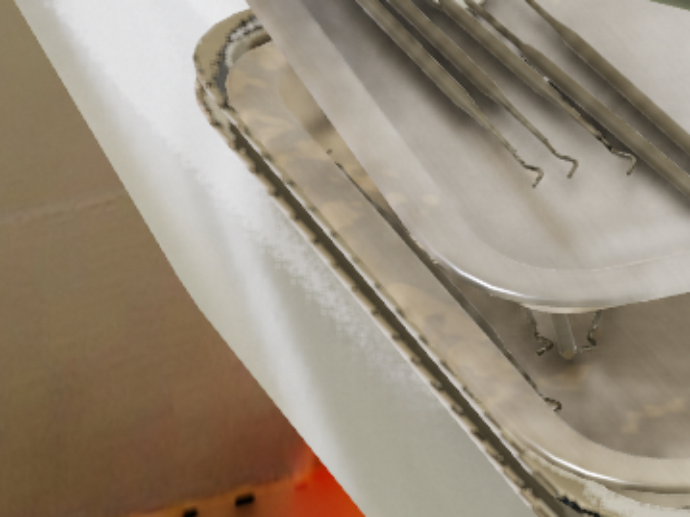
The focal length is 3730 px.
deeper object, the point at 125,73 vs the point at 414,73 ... the point at 125,73
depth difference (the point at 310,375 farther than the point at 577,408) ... 28.7 cm
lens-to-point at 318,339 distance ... 116.8 cm
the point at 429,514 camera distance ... 114.1 cm
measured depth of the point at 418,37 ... 103.3 cm
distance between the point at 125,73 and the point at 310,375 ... 13.2 cm
